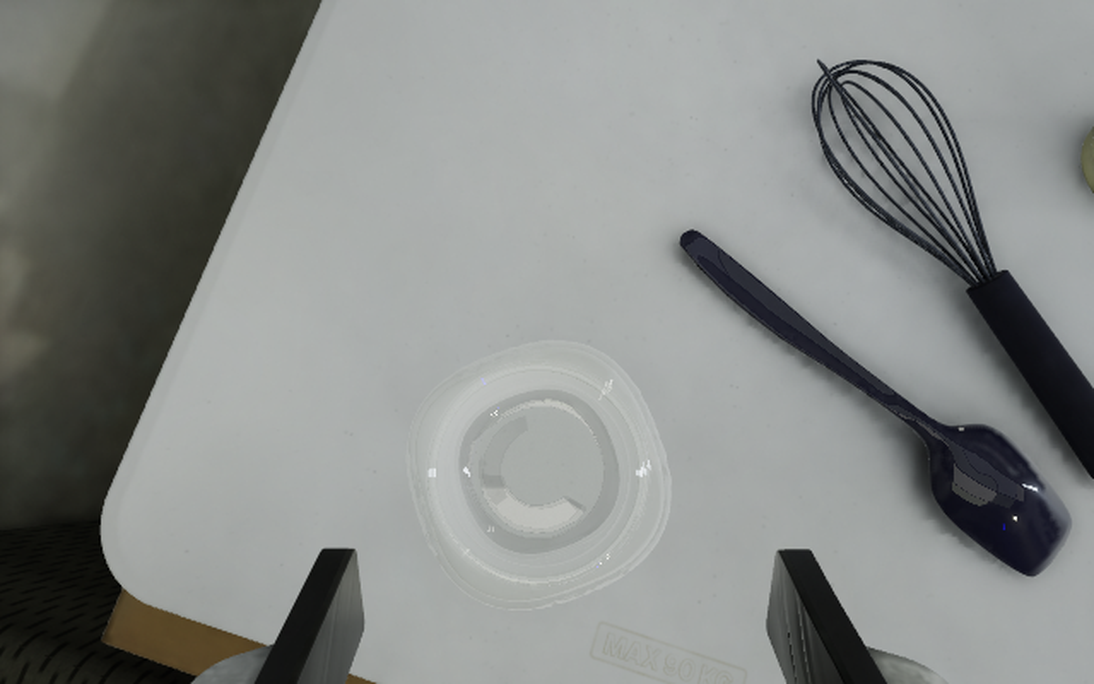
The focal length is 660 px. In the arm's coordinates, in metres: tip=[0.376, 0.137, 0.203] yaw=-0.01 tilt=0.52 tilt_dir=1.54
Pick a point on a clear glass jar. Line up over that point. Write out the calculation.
Clear glass jar: pixel (529, 467)
Spot straight below the gripper: (550, 506)
Gap right in the picture ≈ -0.010 m
Gap up in the picture ≈ 0.019 m
Picture right, in the arm's axes = (cos(yaw), sin(yaw)) = (cos(-0.01), sin(-0.01)) = (1.000, -0.010)
Picture up, in the arm's axes = (-sin(yaw), cos(yaw)) = (0.010, 1.000)
Move = gap right × picture right + gap up × picture up = -0.010 × (1.000, -0.010) + 0.019 × (0.010, 1.000) = (-0.010, 0.019) m
Goal = tip + move = (0.376, 0.137) + (-0.010, 0.019) = (0.366, 0.156) m
Distance to move = √((-0.010)² + 0.019²) = 0.021 m
Lined up before moving (within 0.02 m)? 0.021 ≥ 0.02, so no
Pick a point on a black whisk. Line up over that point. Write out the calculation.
Black whisk: pixel (1014, 312)
Spot straight below the gripper: (550, 506)
Gap right in the picture ≈ 0.235 m
Gap up in the picture ≈ 0.095 m
Picture right, in the arm's axes = (cos(yaw), sin(yaw)) = (cos(-0.01), sin(-0.01)) = (1.000, -0.010)
Picture up, in the arm's axes = (-sin(yaw), cos(yaw)) = (0.010, 1.000)
Move = gap right × picture right + gap up × picture up = 0.235 × (1.000, -0.010) + 0.095 × (0.010, 1.000) = (0.236, 0.093) m
Goal = tip + move = (0.376, 0.137) + (0.236, 0.093) = (0.612, 0.230) m
Distance to move = √(0.236² + 0.093²) = 0.254 m
Lined up before moving (within 0.02 m)? 0.254 ≥ 0.02, so no
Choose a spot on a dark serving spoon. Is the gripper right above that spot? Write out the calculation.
Dark serving spoon: pixel (990, 491)
Spot straight below the gripper: (550, 506)
Gap right in the picture ≈ 0.211 m
Gap up in the picture ≈ 0.007 m
Picture right, in the arm's axes = (cos(yaw), sin(yaw)) = (cos(-0.01), sin(-0.01)) = (1.000, -0.010)
Picture up, in the arm's axes = (-sin(yaw), cos(yaw)) = (0.010, 1.000)
Move = gap right × picture right + gap up × picture up = 0.211 × (1.000, -0.010) + 0.007 × (0.010, 1.000) = (0.211, 0.005) m
Goal = tip + move = (0.376, 0.137) + (0.211, 0.005) = (0.587, 0.142) m
Distance to move = √(0.211² + 0.005²) = 0.211 m
Lined up (within 0.02 m)? 0.211 ≥ 0.02, so no
